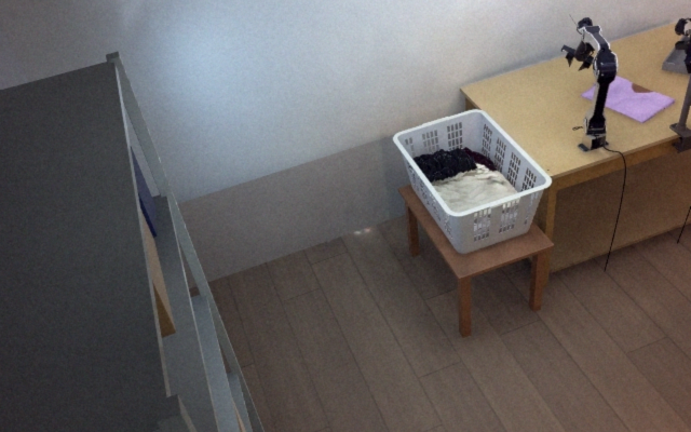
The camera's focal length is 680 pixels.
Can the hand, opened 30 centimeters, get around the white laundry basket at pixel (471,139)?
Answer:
no
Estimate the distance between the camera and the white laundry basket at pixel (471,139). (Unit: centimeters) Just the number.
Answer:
307
